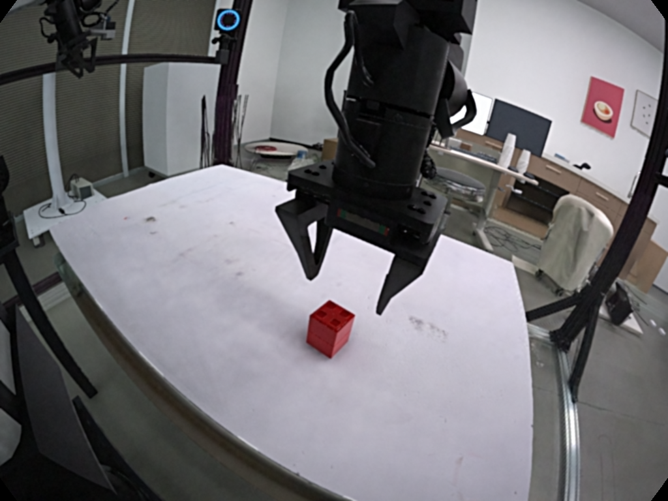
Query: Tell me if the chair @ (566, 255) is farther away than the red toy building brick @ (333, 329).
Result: Yep
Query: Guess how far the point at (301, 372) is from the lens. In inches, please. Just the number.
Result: 9.2
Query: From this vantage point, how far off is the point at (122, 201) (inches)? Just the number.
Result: 18.2
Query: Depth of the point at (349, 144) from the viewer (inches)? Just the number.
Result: 5.5
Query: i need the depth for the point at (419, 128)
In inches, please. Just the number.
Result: 5.6
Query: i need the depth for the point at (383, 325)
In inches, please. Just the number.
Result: 11.9
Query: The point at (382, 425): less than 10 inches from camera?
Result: Yep
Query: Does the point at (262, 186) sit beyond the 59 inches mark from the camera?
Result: Nope
